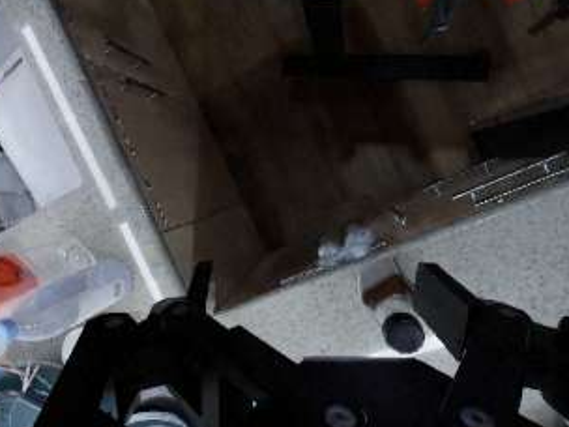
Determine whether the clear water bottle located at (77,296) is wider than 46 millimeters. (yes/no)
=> yes
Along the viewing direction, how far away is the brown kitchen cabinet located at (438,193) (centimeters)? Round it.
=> about 100 centimeters
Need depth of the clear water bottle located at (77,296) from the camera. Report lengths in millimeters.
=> about 567 millimeters
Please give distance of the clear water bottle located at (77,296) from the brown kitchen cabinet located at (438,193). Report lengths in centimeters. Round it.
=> about 92 centimeters
